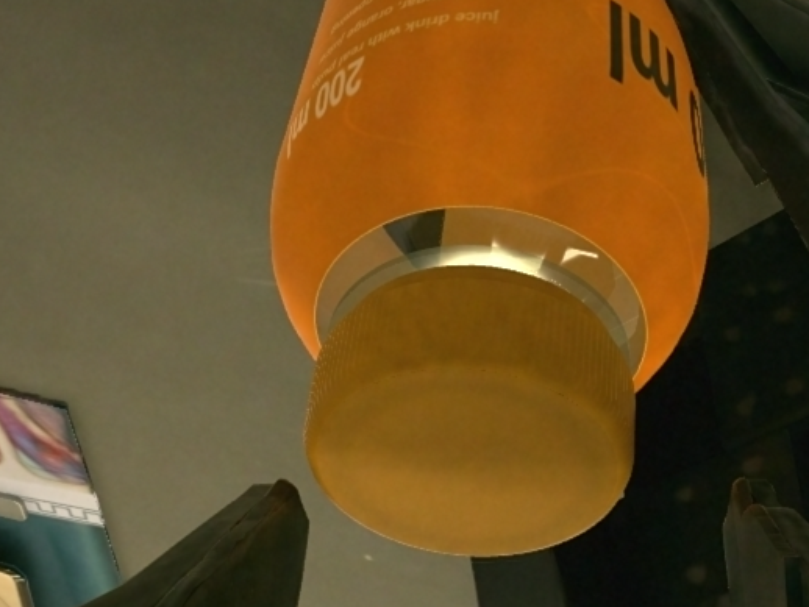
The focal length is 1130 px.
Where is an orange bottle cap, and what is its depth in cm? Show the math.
Location: (530, 462)
Opposite edges: (306, 411), (633, 422)
Size in pixels = sqrt((633 - 306)^2 + (422 - 411)^2) = 327 px
Real size: about 3.7 cm
Depth = focal length * real size / size in pixels = 1130 * 3.7 / 327 = 12.8 cm
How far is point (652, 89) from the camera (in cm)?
14.6
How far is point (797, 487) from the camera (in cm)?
19.8
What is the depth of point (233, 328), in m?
0.353
